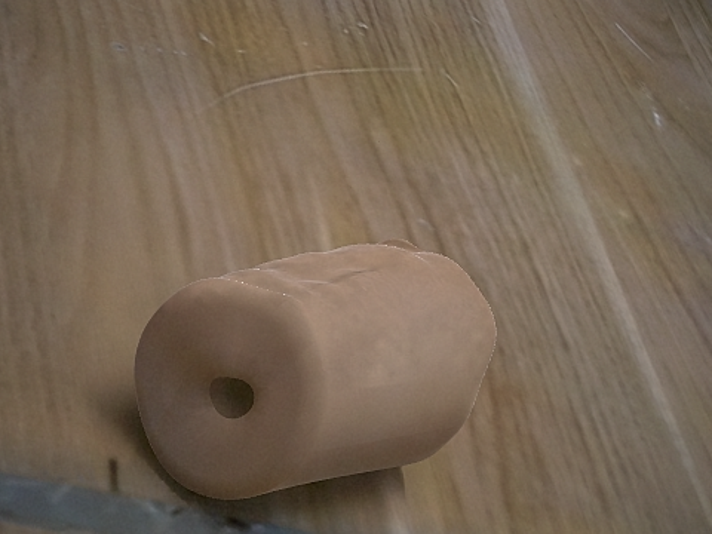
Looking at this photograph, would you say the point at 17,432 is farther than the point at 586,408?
No

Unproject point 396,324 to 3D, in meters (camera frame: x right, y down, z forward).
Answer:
(0.011, 0.015, 0.764)

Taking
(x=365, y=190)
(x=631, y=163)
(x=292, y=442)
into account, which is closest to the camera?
(x=292, y=442)

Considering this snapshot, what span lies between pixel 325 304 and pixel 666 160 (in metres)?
0.303

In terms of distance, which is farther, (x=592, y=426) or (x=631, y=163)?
(x=631, y=163)

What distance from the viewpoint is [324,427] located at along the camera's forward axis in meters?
0.749

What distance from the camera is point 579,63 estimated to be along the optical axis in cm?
106.1

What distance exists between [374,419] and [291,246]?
0.136 metres

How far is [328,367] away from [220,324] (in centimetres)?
3.1

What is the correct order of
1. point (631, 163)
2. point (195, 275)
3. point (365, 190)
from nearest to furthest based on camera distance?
point (195, 275) → point (365, 190) → point (631, 163)

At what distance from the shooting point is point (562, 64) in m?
1.055

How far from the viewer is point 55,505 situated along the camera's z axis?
0.745 meters

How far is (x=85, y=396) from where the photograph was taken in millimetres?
786

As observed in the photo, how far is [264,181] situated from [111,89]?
5.6 cm

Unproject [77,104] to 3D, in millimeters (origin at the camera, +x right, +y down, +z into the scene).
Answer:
(-86, -50, 901)

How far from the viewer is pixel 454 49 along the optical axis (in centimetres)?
103.0

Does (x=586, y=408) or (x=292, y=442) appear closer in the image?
(x=292, y=442)

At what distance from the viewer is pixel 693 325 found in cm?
94.6

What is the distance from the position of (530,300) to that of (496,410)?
0.066 m

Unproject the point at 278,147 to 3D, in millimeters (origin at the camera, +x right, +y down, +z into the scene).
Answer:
(-25, -38, 929)

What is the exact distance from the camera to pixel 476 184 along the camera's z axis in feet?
3.154

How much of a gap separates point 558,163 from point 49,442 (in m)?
0.286

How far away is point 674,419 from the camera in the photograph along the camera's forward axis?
897 millimetres
